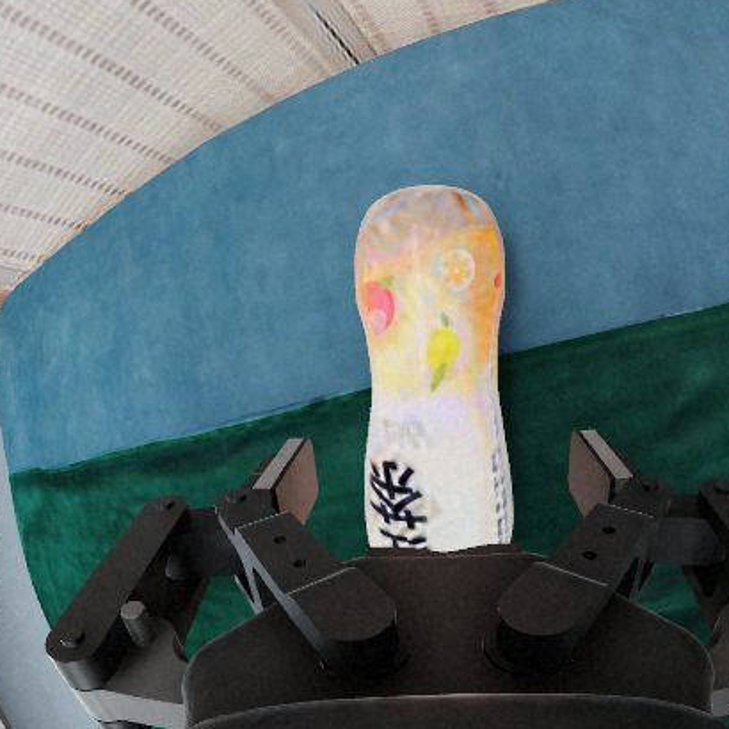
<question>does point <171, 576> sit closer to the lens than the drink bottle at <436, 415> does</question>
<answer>yes</answer>
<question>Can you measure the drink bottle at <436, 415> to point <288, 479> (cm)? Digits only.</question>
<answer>6.6</answer>
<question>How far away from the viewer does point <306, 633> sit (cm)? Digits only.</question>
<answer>6.3</answer>
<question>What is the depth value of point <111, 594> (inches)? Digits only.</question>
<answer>2.8</answer>
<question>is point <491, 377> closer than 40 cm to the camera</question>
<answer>yes</answer>
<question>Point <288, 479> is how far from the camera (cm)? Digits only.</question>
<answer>12.7</answer>
